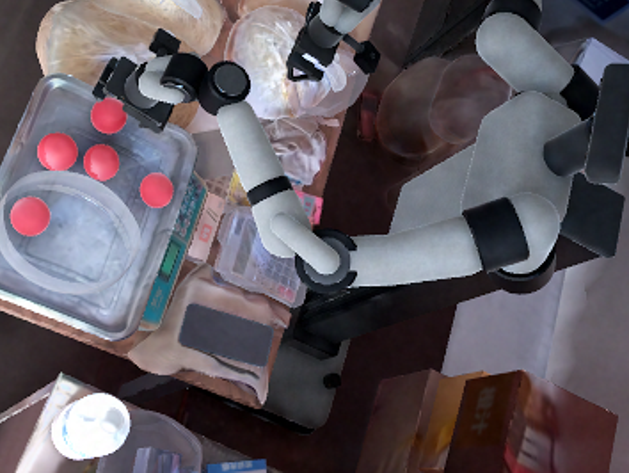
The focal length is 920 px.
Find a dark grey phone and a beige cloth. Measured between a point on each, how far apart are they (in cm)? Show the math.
Dark grey phone: pixel (240, 342), depth ≈ 156.5 cm
Beige cloth: pixel (256, 306), depth ≈ 161.1 cm
Difference across the image ≈ 6.3 cm
Depth difference = 161.1 − 156.5 = 4.6 cm
Straight-line distance = √(difference across the image² + depth difference²) = √(6.3² + 4.6²) = 7.8 cm
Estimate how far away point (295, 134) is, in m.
1.76
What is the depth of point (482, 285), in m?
1.68
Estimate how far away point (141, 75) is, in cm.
134.0
